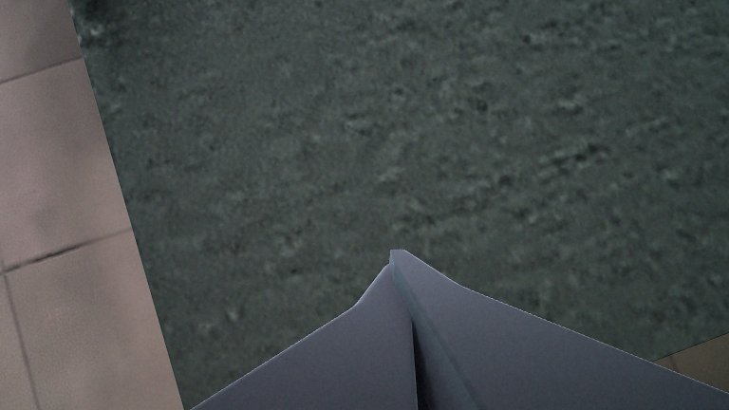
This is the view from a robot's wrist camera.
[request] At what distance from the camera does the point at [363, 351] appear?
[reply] ~2.5 in.
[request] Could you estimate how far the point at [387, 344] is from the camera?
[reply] ~2.6 in.
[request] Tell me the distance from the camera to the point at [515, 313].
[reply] ~2.7 in.
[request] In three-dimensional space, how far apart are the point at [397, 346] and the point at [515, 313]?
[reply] ~0.5 in.
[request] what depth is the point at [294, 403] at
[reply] ~2.0 in.
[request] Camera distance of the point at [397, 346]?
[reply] ~2.6 in.
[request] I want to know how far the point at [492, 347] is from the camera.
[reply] ~2.2 in.
